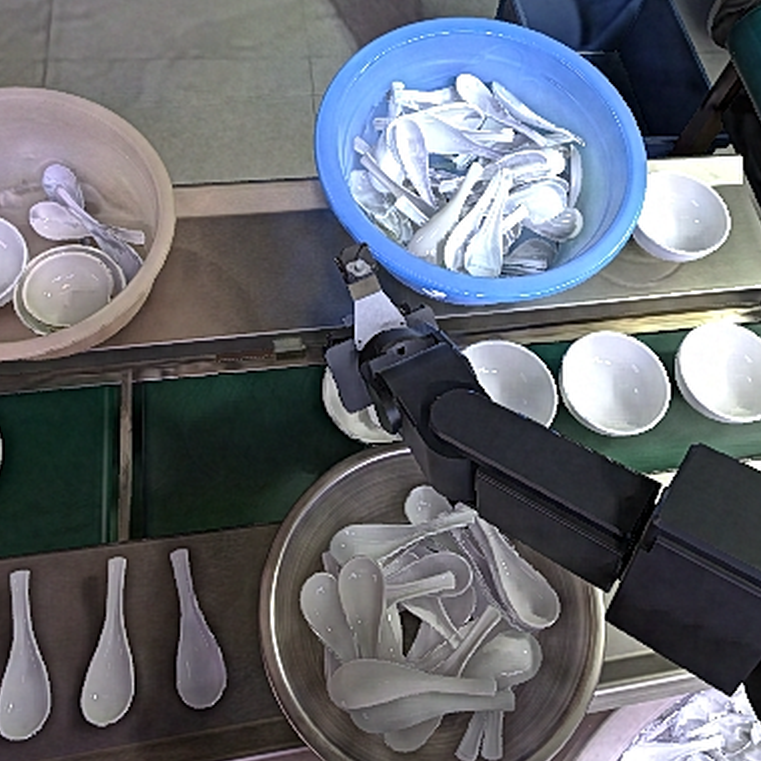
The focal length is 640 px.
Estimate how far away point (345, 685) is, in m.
0.470
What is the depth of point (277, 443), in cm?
65.4
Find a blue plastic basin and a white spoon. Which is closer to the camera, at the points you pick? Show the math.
Blue plastic basin: pixel (359, 97), depth ≈ 65.5 cm
White spoon: pixel (367, 683), depth ≈ 46.7 cm
Comparison: 46.7 < 65.5
Closer: white spoon
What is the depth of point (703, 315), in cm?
77.8
